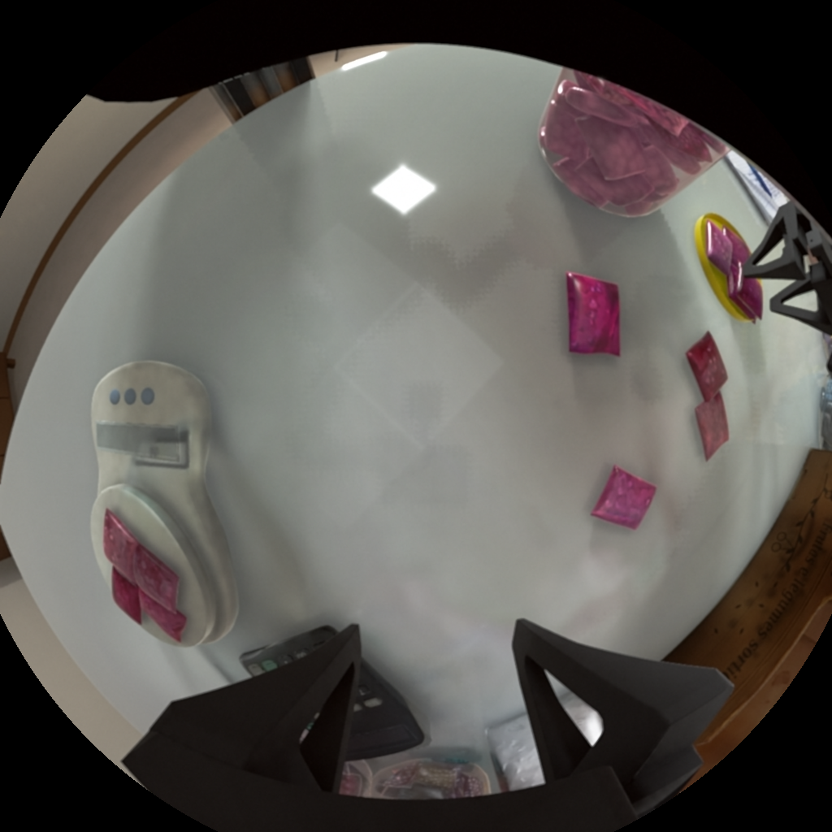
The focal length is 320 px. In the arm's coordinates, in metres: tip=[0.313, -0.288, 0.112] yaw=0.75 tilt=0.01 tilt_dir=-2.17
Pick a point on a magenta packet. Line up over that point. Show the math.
Magenta packet: pixel (594, 315)
Where the gripper would land: (429, 536)
Error right in the picture: about 0.104 m
Error up in the picture: about 0.140 m
Picture right, in the arm's axes = (cos(yaw), sin(yaw)) = (cos(0.75), sin(0.75)) = (0.732, 0.682)
Picture up, in the arm's axes = (-sin(yaw), cos(yaw)) = (-0.682, 0.732)
Move = error right * picture right + error up * picture up = 0.104 * (0.732, 0.682) + 0.140 * (-0.682, 0.732) = (-0.019, 0.173) m
Target = tip + move = (0.313, -0.288) + (-0.019, 0.173) = (0.294, -0.115) m
Distance to move = sqrt((-0.019)^2 + 0.173^2) = 0.174 m
Lined up before moving (within 0.02 m)? 0.174 >= 0.02, so no
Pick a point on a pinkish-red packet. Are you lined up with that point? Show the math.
Pinkish-red packet: pixel (712, 424)
Where the gripper would land: (429, 536)
Error right in the picture: about 0.226 m
Error up in the picture: about 0.070 m
Picture right, in the arm's axes = (cos(yaw), sin(yaw)) = (cos(0.75), sin(0.75)) = (0.732, 0.682)
Picture up, in the arm's axes = (-sin(yaw), cos(yaw)) = (-0.682, 0.732)
Move = error right * picture right + error up * picture up = 0.226 * (0.732, 0.682) + 0.070 * (-0.682, 0.732) = (0.118, 0.205) m
Target = tip + move = (0.313, -0.288) + (0.118, 0.205) = (0.431, -0.083) m
Distance to move = sqrt(0.118^2 + 0.205^2) = 0.237 m
Lined up (within 0.02 m)? 0.237 >= 0.02, so no
